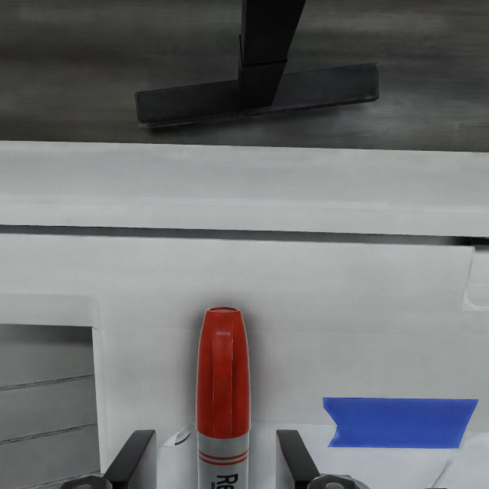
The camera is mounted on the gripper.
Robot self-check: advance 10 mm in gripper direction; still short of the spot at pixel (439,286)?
Yes.
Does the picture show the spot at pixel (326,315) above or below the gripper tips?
Above.
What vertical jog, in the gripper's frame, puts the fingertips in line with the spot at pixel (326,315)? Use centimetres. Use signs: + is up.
4.6
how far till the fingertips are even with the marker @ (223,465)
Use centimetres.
2.6
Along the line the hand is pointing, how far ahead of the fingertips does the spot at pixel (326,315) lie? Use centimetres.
3.0
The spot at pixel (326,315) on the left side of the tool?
No.
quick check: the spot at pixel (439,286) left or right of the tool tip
right
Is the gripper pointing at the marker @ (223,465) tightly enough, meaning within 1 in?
Yes.
